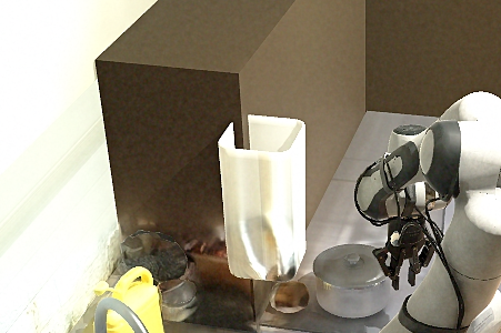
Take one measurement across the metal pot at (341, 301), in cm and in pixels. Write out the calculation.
Actual size ≈ 16.1 cm
Opposite edges: (316, 296), (389, 297)
Apparent size = √((389 - 316)² + (297 - 296)²) = 73 px
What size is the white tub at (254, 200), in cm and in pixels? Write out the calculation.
Actual size ≈ 32.3 cm
Opposite edges: (261, 116), (261, 279)
Apparent size = 279 - 116 = 163 px
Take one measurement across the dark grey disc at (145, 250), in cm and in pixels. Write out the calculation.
Actual size ≈ 14.5 cm
Opposite edges: (123, 240), (186, 269)
Apparent size = √((186 - 123)² + (269 - 240)²) = 69 px
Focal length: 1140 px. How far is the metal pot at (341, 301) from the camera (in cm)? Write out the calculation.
Distance from the camera = focal length × actual size / apparent size = 1140 × 16.1 / 73 = 251.4 cm
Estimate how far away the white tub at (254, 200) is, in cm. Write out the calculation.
Distance from the camera = focal length × actual size / apparent size = 1140 × 32.3 / 163 = 225.9 cm
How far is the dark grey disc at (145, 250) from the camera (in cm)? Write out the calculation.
Distance from the camera = focal length × actual size / apparent size = 1140 × 14.5 / 69 = 239.6 cm
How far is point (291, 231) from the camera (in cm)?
223.6
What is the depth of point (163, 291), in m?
2.426
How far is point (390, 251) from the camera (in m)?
2.285
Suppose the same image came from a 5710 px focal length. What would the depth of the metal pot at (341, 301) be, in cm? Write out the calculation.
Distance from the camera = focal length × actual size / apparent size = 5710 × 16.1 / 73 = 1259.3 cm
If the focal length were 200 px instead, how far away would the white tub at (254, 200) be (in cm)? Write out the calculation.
Distance from the camera = focal length × actual size / apparent size = 200 × 32.3 / 163 = 39.6 cm
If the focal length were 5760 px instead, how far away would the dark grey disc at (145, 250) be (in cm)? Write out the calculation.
Distance from the camera = focal length × actual size / apparent size = 5760 × 14.5 / 69 = 1210.4 cm
